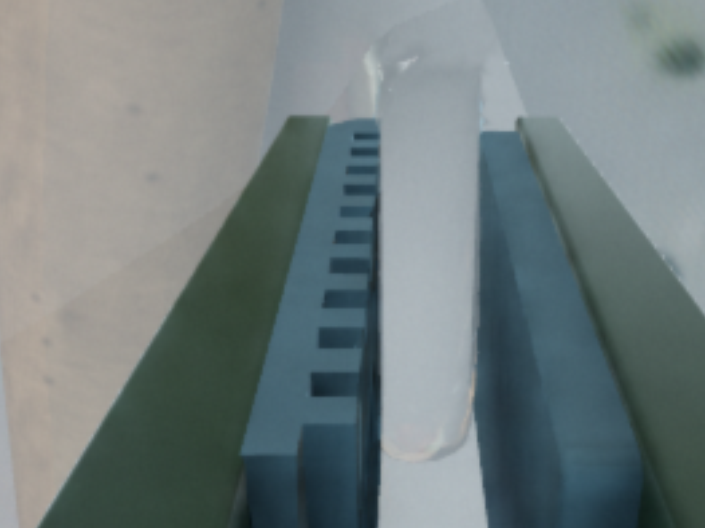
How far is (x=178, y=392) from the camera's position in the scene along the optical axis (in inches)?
1.51

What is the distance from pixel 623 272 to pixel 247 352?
0.064 feet

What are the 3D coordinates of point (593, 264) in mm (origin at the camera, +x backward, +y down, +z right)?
(-49, 0, 12)

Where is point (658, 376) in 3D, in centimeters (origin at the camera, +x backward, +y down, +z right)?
(-3.9, 0.5, 1.2)

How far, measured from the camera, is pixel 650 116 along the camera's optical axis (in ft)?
0.684

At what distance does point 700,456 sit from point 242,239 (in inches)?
1.11

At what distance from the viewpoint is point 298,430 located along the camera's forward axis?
0.036m

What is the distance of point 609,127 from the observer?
21.2cm

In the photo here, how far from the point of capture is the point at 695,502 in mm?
31

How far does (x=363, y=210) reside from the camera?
58 millimetres

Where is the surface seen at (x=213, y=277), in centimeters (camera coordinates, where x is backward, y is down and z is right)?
(-4.9, 0.1, -0.7)

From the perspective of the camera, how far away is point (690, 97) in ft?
0.670

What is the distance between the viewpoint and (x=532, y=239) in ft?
0.179

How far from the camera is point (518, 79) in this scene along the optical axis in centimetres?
21.4
